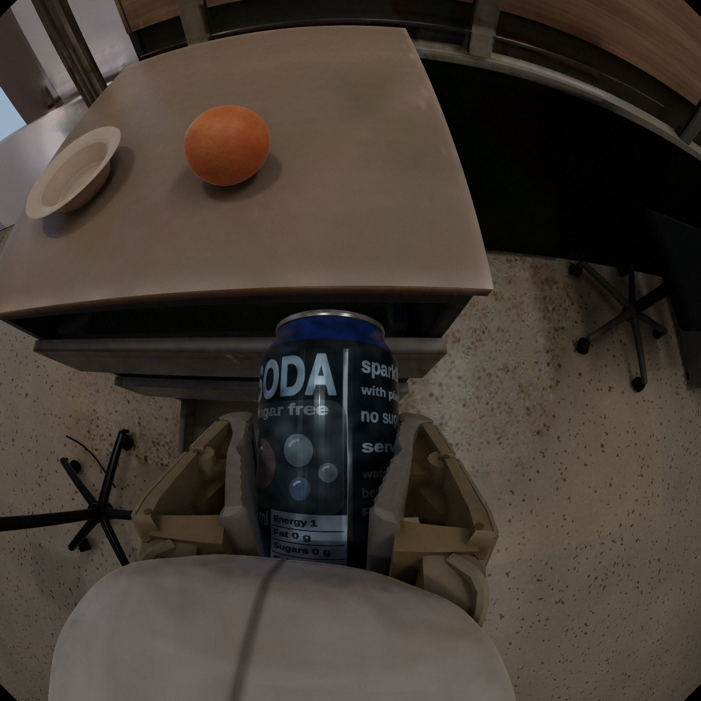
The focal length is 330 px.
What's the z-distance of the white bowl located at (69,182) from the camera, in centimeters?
Maybe 29.8 centimeters.
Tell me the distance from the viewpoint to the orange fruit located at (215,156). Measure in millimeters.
Roughly 227 millimeters.
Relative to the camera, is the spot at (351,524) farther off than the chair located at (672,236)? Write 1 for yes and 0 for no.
0
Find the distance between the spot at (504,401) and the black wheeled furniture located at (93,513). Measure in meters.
Somewhere around 1.418 meters.
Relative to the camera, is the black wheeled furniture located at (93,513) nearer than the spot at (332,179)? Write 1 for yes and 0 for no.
0
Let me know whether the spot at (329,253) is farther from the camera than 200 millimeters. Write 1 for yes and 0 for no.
1
